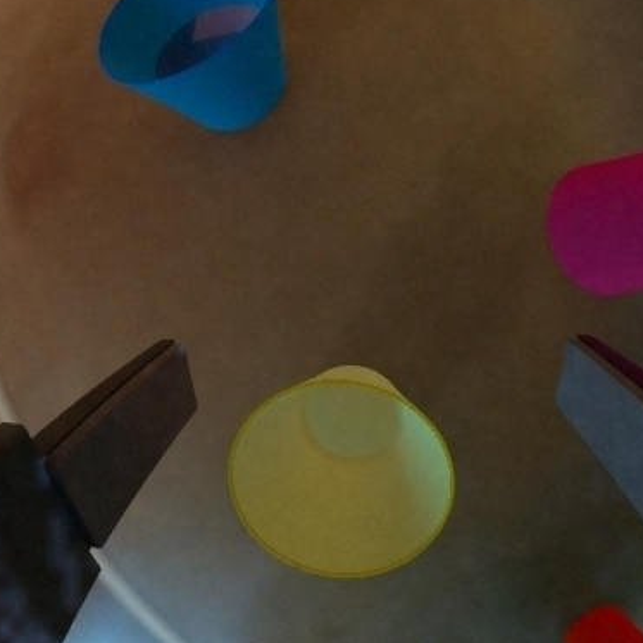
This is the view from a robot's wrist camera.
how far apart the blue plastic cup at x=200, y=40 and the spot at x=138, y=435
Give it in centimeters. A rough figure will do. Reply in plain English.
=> The blue plastic cup at x=200, y=40 and the spot at x=138, y=435 sit about 19 cm from each other.
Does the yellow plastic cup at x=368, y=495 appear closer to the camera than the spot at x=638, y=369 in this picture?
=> no
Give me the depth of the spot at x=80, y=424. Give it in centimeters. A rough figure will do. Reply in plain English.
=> Along the camera's viewing axis, the spot at x=80, y=424 is 5 cm out.
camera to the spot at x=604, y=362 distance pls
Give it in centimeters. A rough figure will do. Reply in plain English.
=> The spot at x=604, y=362 appears at a camera distance of 6 cm.
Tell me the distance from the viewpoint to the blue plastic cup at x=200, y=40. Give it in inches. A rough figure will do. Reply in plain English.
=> The blue plastic cup at x=200, y=40 appears at a camera distance of 6 in.
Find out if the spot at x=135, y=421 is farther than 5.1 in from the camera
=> no
